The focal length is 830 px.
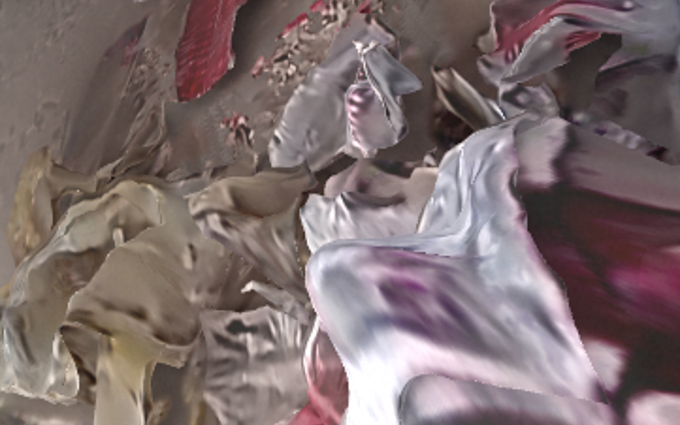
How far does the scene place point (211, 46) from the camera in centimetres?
68.4

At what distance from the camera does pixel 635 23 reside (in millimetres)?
446

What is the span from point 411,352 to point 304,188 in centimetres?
27.2

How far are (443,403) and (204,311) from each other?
1.138 feet

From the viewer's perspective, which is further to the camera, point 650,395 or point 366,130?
point 366,130

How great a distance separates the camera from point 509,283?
254 mm

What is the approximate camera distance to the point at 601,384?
226mm

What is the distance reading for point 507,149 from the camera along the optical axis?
0.314m

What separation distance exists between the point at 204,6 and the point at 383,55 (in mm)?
267

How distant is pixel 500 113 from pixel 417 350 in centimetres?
23.7

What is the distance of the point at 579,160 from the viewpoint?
0.309 m

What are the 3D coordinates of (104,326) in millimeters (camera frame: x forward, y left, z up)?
(590, 161, -79)

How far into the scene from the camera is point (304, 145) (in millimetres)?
585

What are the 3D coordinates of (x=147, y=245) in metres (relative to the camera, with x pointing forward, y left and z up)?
(0.624, 0.139, -0.024)

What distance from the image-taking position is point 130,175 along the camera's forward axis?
678 mm

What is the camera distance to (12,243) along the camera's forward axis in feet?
2.449

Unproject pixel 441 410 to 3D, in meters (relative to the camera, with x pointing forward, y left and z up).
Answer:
(0.269, -0.033, -0.065)

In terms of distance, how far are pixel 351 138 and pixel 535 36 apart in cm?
12.9

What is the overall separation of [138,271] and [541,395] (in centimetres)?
42.4
